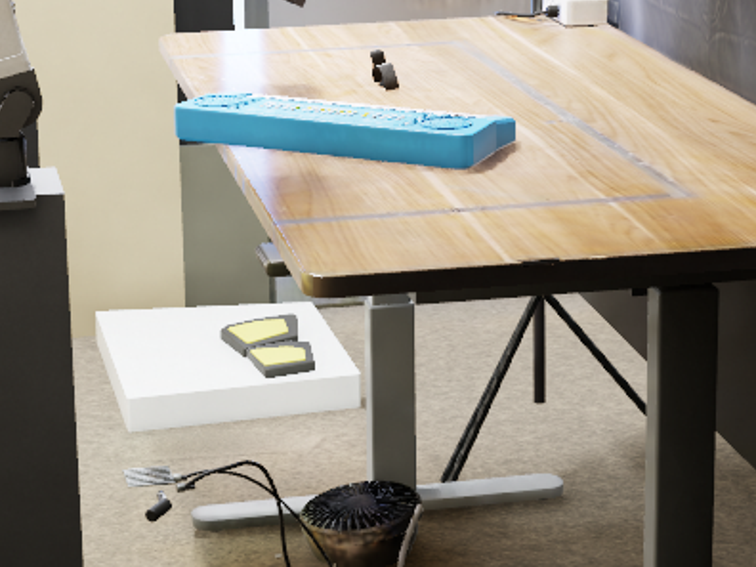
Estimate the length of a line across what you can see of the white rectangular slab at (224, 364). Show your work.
Actual size ~ 49.9 cm
Edges: (107, 372), (349, 356)
Apparent size = sqrt((349 - 107)**2 + (372 - 356)**2) = 243 px
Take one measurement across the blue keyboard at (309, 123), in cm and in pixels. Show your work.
Actual size ~ 44.1 cm
Edges: (174, 109), (507, 145)
Apparent size = sqrt((507 - 174)**2 + (145 - 109)**2) = 335 px
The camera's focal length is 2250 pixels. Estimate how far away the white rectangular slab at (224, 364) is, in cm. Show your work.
Distance = focal length * actual size / apparent size = 2250 * 49.9 / 243 = 462.0 cm
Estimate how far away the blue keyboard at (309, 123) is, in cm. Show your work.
Distance = focal length * actual size / apparent size = 2250 * 44.1 / 335 = 296.2 cm
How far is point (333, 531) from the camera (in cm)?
372.1
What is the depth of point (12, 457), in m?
2.786
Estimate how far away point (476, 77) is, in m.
3.302
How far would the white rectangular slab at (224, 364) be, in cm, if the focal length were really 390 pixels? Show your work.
Distance = focal length * actual size / apparent size = 390 * 49.9 / 243 = 80.1 cm
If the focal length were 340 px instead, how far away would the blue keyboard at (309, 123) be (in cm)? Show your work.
Distance = focal length * actual size / apparent size = 340 * 44.1 / 335 = 44.8 cm
